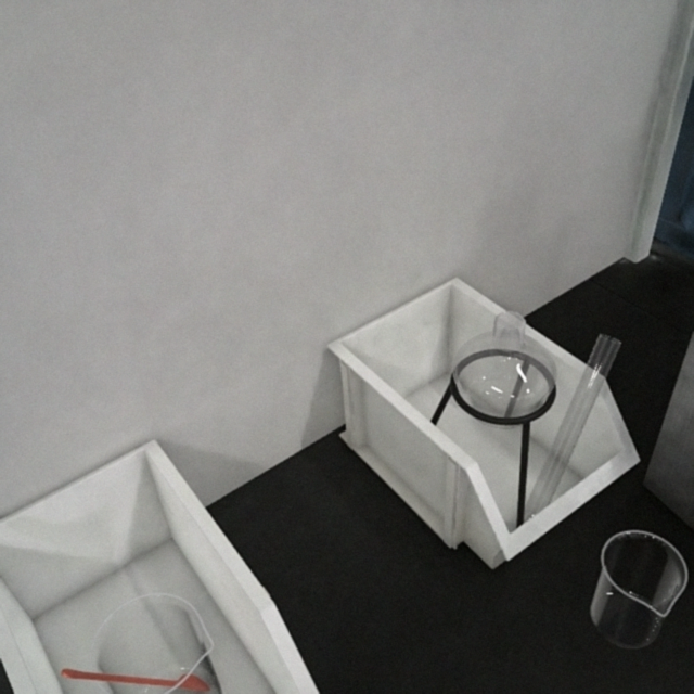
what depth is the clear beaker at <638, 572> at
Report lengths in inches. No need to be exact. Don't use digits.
twenty-two inches
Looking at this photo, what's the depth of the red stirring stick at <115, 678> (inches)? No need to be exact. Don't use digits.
eighteen inches
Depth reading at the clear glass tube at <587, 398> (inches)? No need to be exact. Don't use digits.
twenty-three inches
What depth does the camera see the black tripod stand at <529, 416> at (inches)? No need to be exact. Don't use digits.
twenty-two inches
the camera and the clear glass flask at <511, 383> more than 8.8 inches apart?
yes
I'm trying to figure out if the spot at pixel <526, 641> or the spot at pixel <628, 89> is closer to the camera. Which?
the spot at pixel <526, 641>
